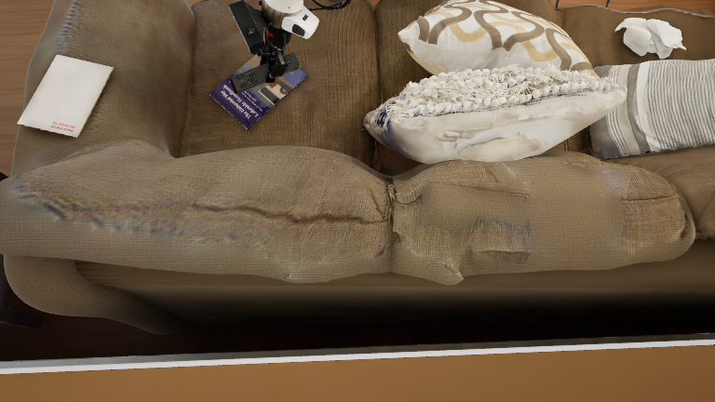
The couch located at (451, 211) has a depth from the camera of ninety-one centimetres.
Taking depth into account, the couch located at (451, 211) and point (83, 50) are ninety centimetres apart.
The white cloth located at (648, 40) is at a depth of one hundred forty-five centimetres.
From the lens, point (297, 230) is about ninety-one centimetres away.
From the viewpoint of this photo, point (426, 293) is one hundred eight centimetres away.
